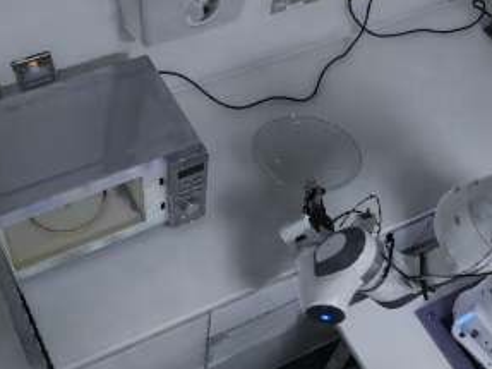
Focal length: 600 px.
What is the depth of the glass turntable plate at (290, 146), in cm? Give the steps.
Physical size ≈ 25.4 cm
Edges: (252, 140), (361, 167)
Apparent size = √((361 - 252)² + (167 - 140)²) = 112 px
Depth = focal length · physical size / apparent size = 600 · 25.4 / 112 = 136.1 cm
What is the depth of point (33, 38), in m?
1.239
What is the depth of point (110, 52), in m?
1.362
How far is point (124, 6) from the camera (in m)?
1.227
